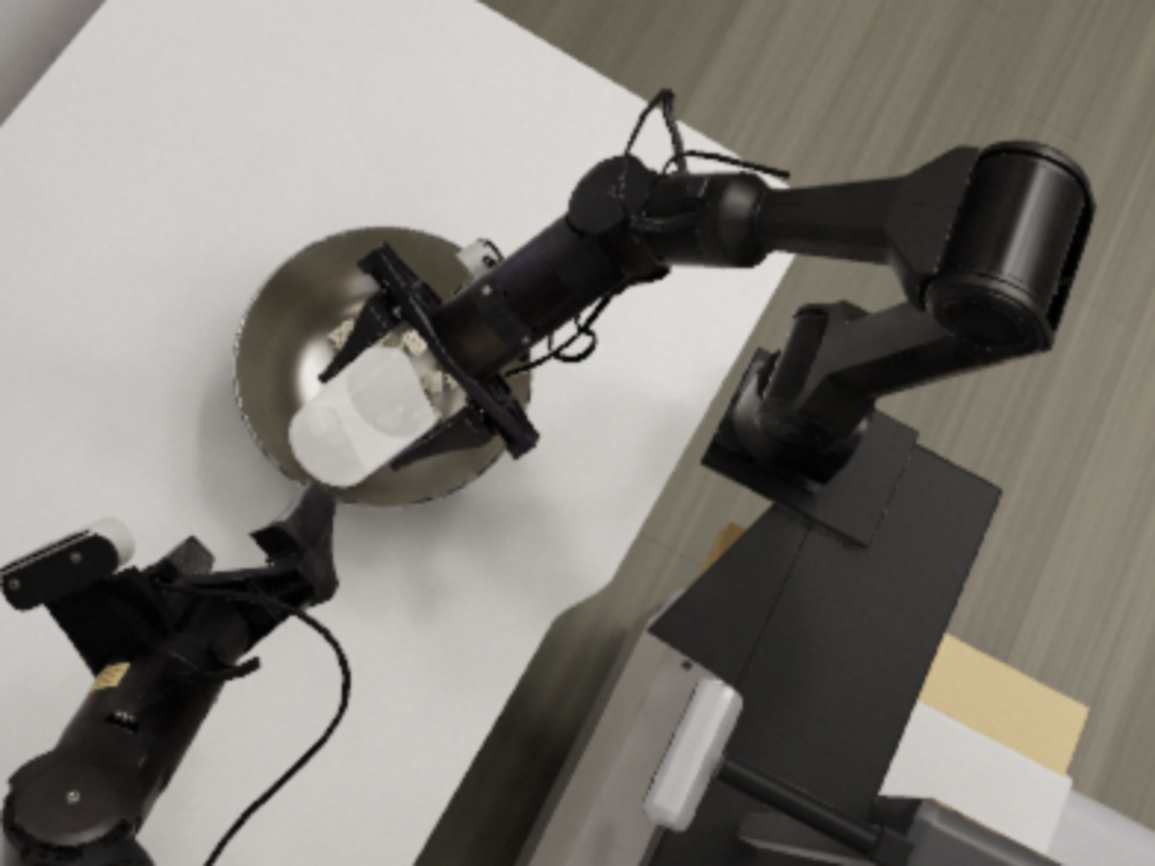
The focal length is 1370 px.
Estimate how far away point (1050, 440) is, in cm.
201.8
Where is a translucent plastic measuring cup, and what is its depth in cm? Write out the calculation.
Position in the image: (328, 434)
Endpoints: (300, 462), (415, 376)
Span in pixels = sqrt((415 - 300)^2 + (462 - 376)^2) = 144 px
Actual span ≈ 9.5 cm
Distance from the camera = focal length * actual span / span in pixels = 1370 * 9.5 / 144 = 90.4 cm
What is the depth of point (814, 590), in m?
1.088
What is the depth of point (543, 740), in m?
1.768
